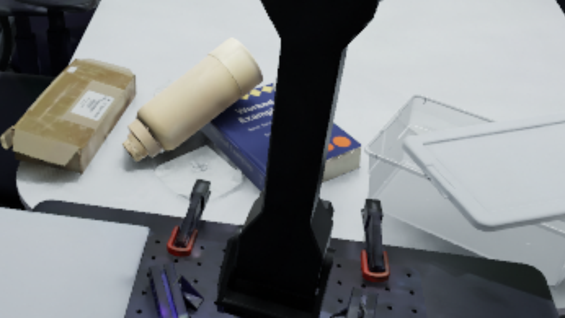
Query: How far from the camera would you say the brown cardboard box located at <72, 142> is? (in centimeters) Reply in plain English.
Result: Its depth is about 101.8 cm.
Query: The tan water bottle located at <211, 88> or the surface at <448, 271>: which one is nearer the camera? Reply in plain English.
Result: the surface at <448, 271>
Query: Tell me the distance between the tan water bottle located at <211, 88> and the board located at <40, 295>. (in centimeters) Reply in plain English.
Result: Around 51.1 cm.
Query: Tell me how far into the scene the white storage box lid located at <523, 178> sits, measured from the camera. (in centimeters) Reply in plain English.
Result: 94.3 cm.
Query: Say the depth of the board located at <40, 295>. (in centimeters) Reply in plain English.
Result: The board located at <40, 295> sits about 64.0 cm away.
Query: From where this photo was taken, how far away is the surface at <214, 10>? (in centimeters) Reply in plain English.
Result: About 157.1 cm from the camera.
